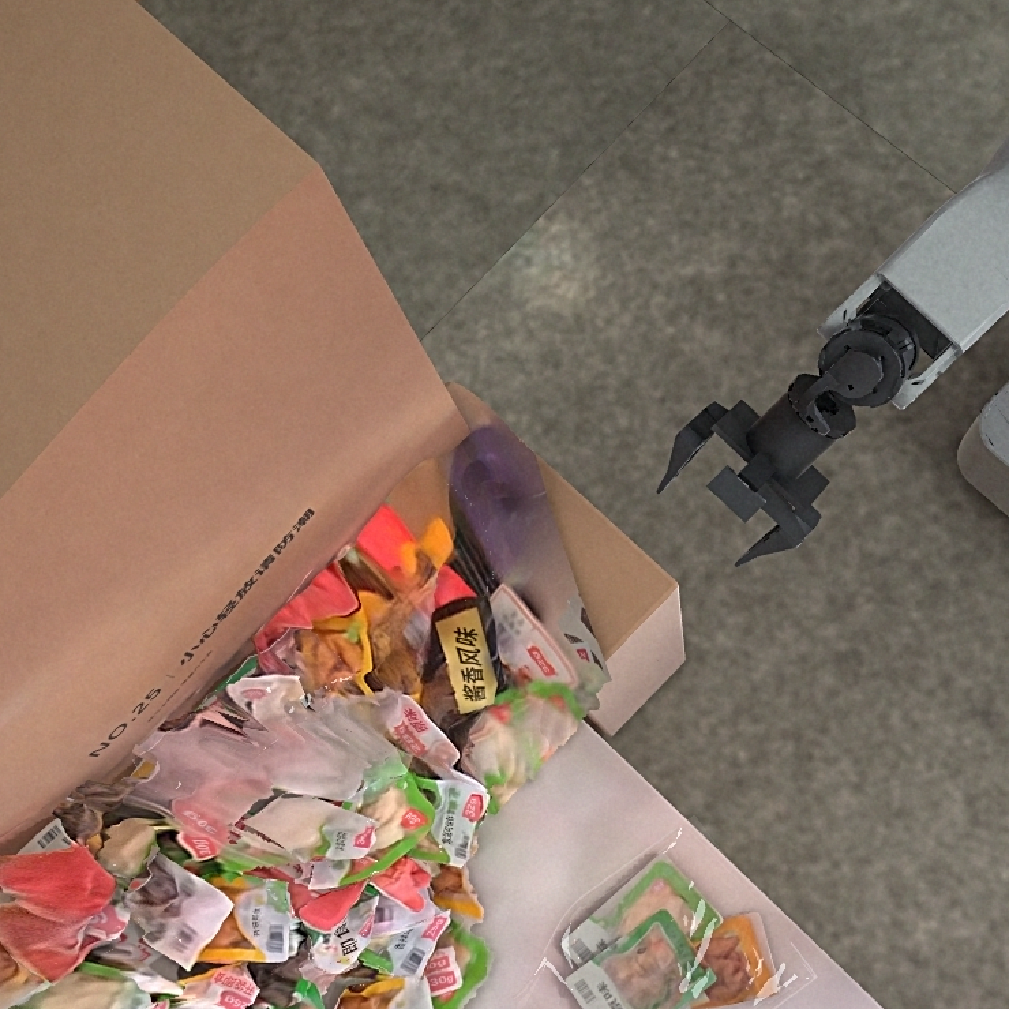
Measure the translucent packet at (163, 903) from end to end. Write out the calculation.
Actual span ≈ 9.2 cm
Edge pixels: (132, 882), (213, 936)
Span in pixels = √((213 - 132)² + (936 - 882)²) = 97 px
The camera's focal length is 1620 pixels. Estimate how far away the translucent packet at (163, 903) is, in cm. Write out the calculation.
Depth = focal length · actual span / span in pixels = 1620 · 9.2 / 97 = 153.6 cm
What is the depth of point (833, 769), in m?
2.28
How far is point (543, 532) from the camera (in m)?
1.67
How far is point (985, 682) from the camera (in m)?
2.26
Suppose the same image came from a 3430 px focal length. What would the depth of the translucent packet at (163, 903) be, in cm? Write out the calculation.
Depth = focal length · actual span / span in pixels = 3430 · 9.2 / 97 = 325.3 cm
